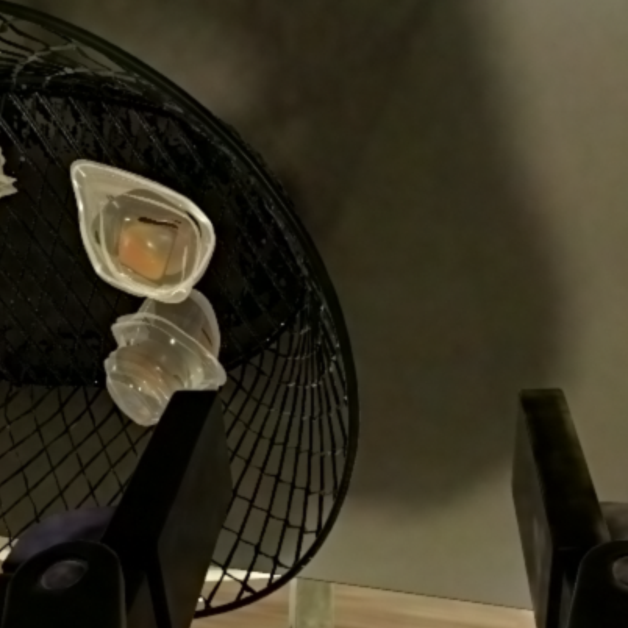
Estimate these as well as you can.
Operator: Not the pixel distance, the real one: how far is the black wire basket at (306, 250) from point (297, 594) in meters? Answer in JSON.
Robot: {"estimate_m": 0.421}
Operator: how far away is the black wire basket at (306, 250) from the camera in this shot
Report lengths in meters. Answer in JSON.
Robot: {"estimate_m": 0.163}
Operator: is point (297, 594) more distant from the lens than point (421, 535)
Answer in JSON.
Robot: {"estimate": true}
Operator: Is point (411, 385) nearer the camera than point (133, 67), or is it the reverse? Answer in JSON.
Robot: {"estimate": "point (133, 67)"}
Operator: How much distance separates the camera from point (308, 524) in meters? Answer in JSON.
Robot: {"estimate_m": 0.337}
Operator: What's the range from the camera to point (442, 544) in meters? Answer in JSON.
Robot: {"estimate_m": 0.335}
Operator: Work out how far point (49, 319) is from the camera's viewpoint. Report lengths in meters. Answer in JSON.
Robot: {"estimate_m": 0.306}
